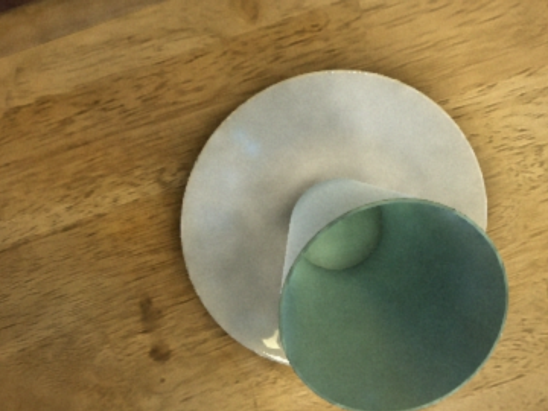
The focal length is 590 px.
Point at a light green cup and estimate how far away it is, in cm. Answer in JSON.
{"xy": [376, 318], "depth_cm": 29.9}
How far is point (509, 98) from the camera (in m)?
0.33
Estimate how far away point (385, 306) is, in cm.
30.4
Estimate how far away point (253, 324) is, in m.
0.35
